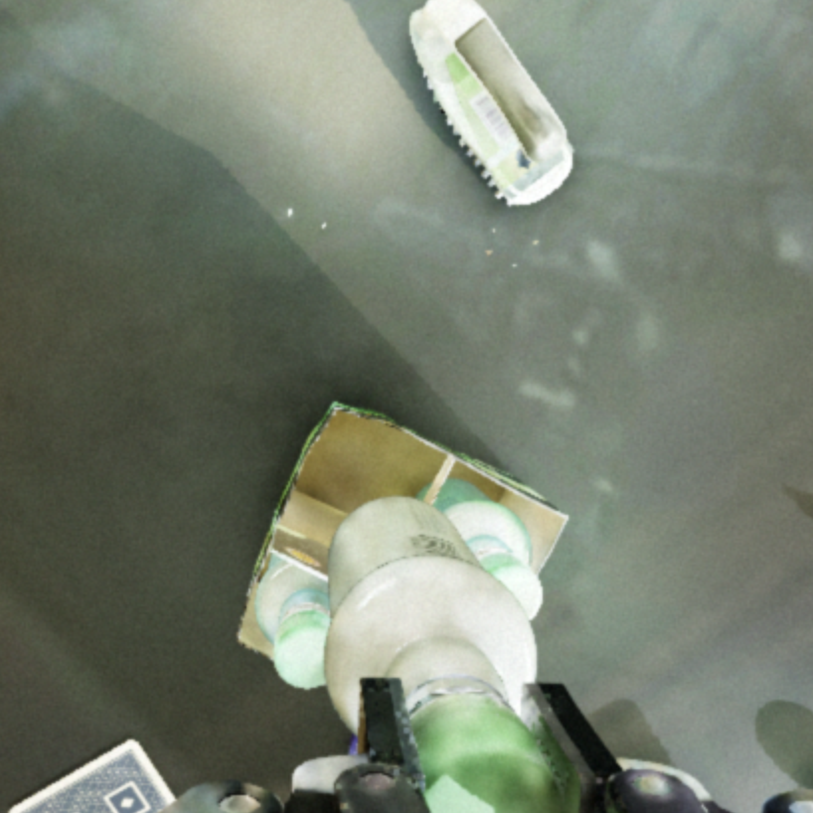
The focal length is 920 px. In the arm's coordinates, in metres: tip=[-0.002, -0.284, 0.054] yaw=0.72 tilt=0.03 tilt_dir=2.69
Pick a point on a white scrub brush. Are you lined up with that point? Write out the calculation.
White scrub brush: pixel (489, 114)
Where the gripper would land: (453, 718)
Gap right in the picture ≈ 0.053 m
Gap up in the picture ≈ 0.182 m
Picture right, in the arm's axes = (cos(yaw), sin(yaw)) = (cos(0.72), sin(0.72)) = (0.752, 0.659)
Picture up, in the arm's axes = (-sin(yaw), cos(yaw)) = (-0.659, 0.752)
Move = gap right * picture right + gap up * picture up = 0.053 * (0.752, 0.659) + 0.182 * (-0.659, 0.752) = (-0.080, 0.172) m
Target = tip + move = (-0.002, -0.284) + (-0.080, 0.172) = (-0.082, -0.112) m
Distance to move = sqrt((-0.080)^2 + 0.172^2) = 0.190 m
Lined up (within 0.02 m)? 0.190 >= 0.02, so no
